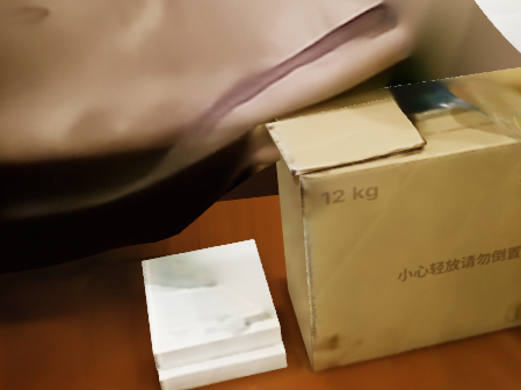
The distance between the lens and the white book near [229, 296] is 0.84 metres.
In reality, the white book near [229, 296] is 0.12 metres wide.
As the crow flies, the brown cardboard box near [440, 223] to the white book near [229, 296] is 0.24 metres.
